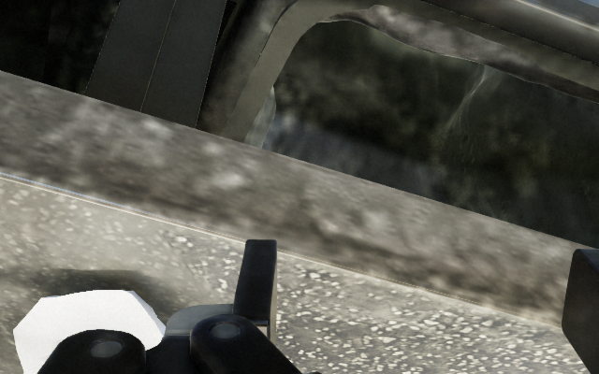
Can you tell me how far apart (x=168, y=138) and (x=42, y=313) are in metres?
0.062

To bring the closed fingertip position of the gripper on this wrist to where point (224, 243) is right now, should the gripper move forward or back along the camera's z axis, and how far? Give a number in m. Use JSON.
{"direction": "forward", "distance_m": 0.023}

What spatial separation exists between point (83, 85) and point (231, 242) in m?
0.315

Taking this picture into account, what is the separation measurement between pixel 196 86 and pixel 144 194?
0.086m

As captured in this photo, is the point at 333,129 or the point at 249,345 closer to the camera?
the point at 249,345

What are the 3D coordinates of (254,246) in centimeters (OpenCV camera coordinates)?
(-1.0, 1.3, 15.6)

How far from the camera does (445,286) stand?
0.209 meters

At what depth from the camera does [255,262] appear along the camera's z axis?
148mm

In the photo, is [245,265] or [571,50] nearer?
[245,265]

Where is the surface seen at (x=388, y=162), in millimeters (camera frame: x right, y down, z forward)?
(96, -27, 772)

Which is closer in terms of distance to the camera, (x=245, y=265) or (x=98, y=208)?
(x=245, y=265)

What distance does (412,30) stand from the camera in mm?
383

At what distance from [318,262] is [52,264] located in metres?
0.079

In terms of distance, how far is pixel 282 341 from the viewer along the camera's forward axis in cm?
23.9

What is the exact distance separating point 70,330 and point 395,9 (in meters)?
0.244

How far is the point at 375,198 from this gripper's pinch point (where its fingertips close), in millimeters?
49

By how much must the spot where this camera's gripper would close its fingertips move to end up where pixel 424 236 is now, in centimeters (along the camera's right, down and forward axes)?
(0.9, -0.5, 4.4)

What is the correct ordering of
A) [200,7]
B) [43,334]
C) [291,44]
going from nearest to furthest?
1. [43,334]
2. [200,7]
3. [291,44]

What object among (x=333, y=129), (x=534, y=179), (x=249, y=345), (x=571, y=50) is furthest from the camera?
(x=333, y=129)

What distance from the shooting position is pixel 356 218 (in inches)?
8.33

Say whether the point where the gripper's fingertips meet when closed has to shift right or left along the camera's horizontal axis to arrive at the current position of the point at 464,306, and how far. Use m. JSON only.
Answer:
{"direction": "right", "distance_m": 0.020}

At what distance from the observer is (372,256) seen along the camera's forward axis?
0.206m

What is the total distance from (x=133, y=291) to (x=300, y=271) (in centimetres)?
5.2

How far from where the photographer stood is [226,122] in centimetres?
45.5

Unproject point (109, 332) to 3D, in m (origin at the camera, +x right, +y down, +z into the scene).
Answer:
(-0.031, 0.024, 0.117)

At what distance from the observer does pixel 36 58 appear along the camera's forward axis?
0.723 m

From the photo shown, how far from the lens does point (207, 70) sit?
0.274 meters
